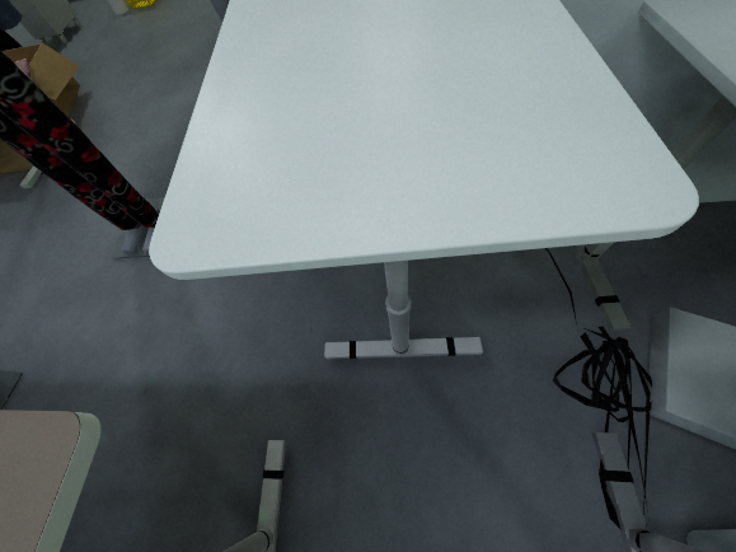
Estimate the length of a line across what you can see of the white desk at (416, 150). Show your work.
Actual span ≈ 60.4 cm
Endpoints: (180, 150), (669, 150)
Span in pixels = 669 − 180 = 489 px
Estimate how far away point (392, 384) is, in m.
1.087
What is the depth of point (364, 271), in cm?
132.2
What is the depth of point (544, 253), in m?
1.240
